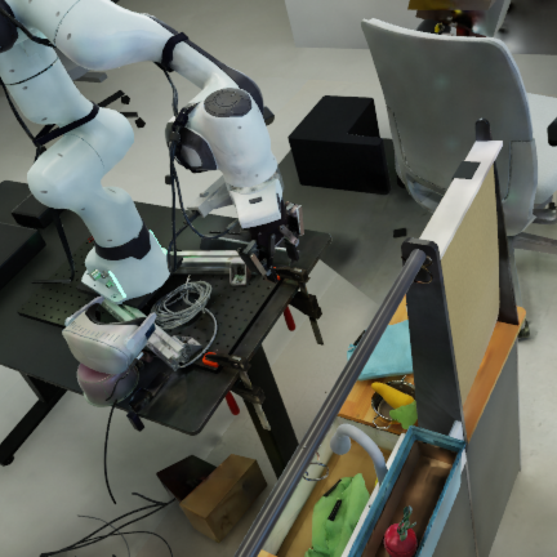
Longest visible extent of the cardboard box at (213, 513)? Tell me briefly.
Roughly 25 centimeters at its longest.

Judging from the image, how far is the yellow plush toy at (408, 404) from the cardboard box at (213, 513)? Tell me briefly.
Roughly 76 centimeters.

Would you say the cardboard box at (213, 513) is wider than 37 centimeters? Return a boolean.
false

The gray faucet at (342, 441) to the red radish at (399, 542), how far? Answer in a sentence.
I'd say 21 centimeters.

